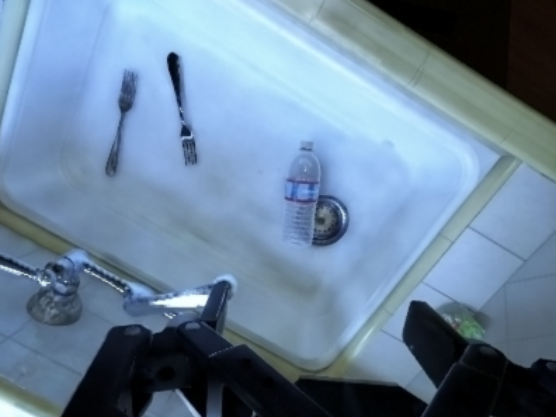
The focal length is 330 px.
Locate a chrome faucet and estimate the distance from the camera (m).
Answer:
(171,305), 0.367 m

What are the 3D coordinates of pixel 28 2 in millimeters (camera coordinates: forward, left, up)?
(516, 371, 297)

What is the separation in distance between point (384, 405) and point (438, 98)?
0.492 meters

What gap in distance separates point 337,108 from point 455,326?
0.413 meters

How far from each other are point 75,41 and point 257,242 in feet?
1.608

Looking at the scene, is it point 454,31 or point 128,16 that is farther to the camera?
point 454,31

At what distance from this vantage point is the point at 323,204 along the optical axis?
72.1cm

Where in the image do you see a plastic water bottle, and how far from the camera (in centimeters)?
[301,188], 64.0 centimeters

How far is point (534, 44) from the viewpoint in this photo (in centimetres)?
132.6

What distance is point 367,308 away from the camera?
589 millimetres

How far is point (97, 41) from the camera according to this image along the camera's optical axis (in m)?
0.634

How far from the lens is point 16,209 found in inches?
22.86

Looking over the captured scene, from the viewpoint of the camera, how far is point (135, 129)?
69.4 centimetres

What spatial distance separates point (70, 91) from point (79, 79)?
2.8 cm

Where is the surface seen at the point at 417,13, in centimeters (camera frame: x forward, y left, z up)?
(120.4, -44.0, 60.5)

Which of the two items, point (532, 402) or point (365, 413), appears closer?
point (365, 413)

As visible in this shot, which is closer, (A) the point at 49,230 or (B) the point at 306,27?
(B) the point at 306,27

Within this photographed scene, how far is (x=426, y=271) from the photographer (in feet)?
1.779

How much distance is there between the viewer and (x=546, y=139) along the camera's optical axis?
1.618 ft
